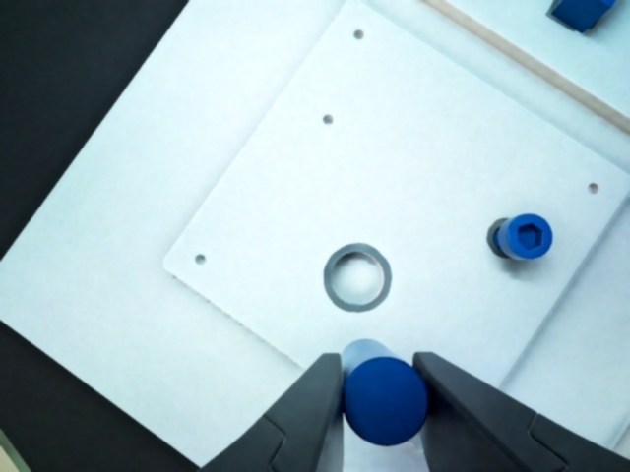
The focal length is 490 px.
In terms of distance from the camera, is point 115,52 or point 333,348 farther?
point 115,52

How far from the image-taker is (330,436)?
0.241ft

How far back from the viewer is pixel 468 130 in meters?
0.157

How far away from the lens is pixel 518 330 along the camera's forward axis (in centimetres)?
15.2

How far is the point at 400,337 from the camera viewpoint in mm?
153

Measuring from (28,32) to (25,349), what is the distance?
11.5 cm

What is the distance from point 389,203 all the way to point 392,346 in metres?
0.046

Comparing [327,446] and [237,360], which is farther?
[237,360]

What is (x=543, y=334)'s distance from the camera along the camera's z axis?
160mm

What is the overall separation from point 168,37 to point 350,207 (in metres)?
0.089

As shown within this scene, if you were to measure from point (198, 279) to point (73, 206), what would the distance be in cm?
5.3

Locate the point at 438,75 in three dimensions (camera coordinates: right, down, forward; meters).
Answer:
(0.040, -0.052, 0.158)

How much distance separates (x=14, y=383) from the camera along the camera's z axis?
0.170 m

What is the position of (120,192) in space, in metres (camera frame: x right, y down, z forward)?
(-0.067, -0.015, 0.167)

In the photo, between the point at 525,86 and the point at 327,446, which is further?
the point at 525,86

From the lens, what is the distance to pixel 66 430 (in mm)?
169

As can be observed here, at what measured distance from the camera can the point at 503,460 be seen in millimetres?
63

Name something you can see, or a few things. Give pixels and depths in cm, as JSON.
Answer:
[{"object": "blue peg", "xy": [386, 384], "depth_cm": 8.9}]
